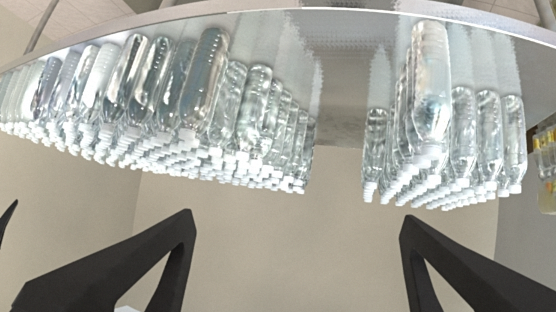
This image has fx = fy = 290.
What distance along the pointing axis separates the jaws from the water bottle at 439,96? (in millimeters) 251 mm
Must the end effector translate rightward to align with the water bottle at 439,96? Yes
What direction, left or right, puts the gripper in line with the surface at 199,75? Left
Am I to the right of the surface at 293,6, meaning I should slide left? Yes
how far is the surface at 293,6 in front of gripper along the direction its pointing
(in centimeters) 38.8 cm
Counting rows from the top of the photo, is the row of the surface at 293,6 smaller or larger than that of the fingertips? Smaller
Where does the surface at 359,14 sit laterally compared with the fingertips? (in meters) 0.086 m to the right
